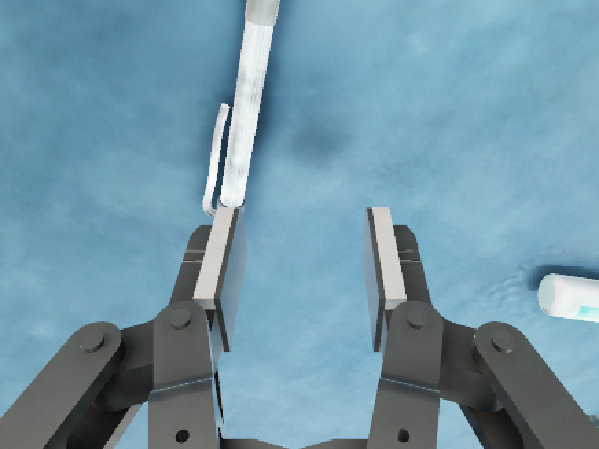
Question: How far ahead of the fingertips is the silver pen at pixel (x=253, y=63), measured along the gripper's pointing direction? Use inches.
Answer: Close to 1.4 inches.

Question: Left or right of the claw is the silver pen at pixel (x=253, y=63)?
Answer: Left.

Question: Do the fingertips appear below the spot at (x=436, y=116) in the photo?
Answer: Yes.

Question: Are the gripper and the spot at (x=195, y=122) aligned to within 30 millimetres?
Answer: No

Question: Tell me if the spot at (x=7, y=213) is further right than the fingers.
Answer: No

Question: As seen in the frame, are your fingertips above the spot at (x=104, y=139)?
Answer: No.

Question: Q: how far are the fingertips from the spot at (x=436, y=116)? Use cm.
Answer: The gap is 6.6 centimetres.

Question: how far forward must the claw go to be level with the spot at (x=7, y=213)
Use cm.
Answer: Around 4.1 centimetres to go.

